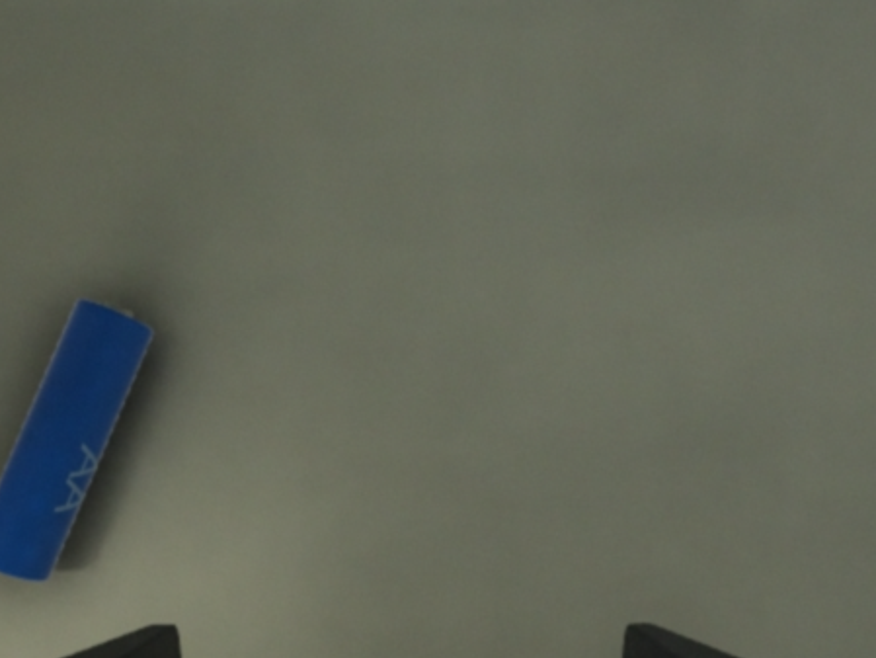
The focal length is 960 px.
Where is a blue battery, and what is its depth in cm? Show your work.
Location: (79, 411)
Endpoints: (5, 573), (119, 306)
Span in the image = √((119 − 5)² + (573 − 306)²) = 290 px
Physical span ≈ 4.9 cm
Distance = focal length × physical span ÷ span in the image = 960 × 4.9 ÷ 290 = 16.2 cm
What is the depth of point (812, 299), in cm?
17.2
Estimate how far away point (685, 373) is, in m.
0.172
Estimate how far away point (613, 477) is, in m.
0.172
